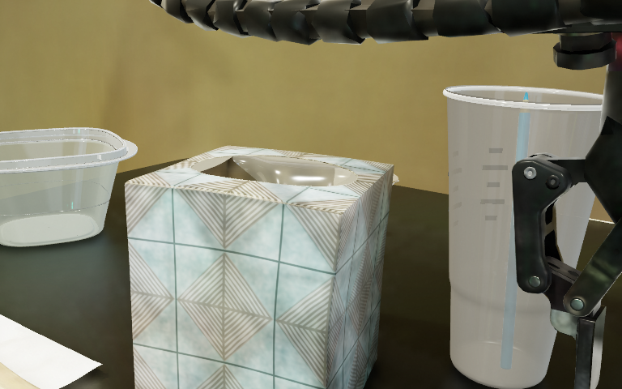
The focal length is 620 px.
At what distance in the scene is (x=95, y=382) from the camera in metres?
0.369

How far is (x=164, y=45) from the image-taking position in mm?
1053

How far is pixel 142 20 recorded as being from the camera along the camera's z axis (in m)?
1.069

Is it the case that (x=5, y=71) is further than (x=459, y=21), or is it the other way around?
(x=5, y=71)

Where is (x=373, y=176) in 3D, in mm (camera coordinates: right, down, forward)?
(34, -10, 334)

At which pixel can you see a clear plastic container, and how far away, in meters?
[36,197], 0.555 meters

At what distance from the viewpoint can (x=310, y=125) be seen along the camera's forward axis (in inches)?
36.40

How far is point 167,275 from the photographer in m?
0.307

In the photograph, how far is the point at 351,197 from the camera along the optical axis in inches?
11.44

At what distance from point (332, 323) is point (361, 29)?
165 millimetres

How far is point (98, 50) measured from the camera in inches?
45.12

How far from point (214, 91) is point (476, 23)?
0.912 metres

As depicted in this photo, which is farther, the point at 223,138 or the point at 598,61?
the point at 223,138

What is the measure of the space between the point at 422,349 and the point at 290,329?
162mm

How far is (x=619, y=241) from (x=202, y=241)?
0.180 m

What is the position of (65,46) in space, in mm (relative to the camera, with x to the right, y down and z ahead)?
(-471, -283, 1195)

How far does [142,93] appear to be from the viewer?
1.106 m

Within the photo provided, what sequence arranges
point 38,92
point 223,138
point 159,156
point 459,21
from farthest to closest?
point 38,92, point 159,156, point 223,138, point 459,21
